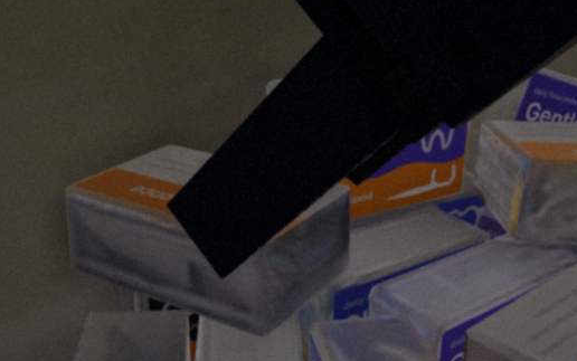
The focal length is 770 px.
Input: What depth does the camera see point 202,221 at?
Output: approx. 21.3 cm
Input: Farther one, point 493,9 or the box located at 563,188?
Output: the box located at 563,188
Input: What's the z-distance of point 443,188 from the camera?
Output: approx. 34.3 cm
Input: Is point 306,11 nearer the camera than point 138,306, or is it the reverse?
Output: point 306,11
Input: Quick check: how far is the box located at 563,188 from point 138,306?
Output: approx. 16.7 cm
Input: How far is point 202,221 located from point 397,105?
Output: approx. 8.6 cm
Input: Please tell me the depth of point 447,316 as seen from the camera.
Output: approx. 25.8 cm
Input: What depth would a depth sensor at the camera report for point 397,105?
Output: approx. 14.4 cm
